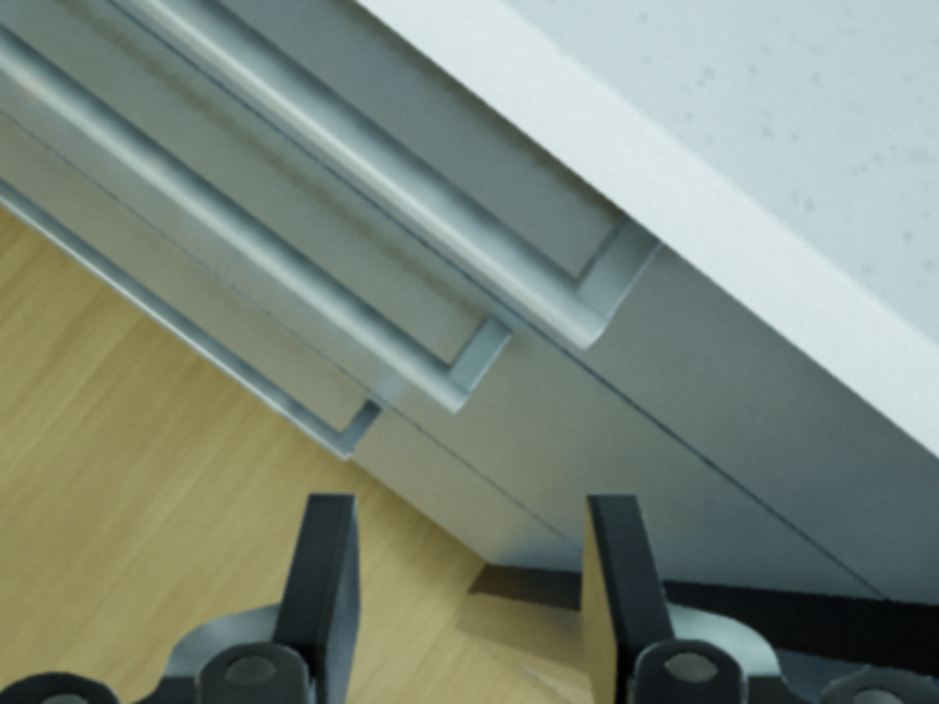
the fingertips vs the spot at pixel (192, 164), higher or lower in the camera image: lower
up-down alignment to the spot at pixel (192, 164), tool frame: down 0.039 m
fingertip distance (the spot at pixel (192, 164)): 0.400 m
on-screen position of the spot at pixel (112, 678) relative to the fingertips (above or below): below
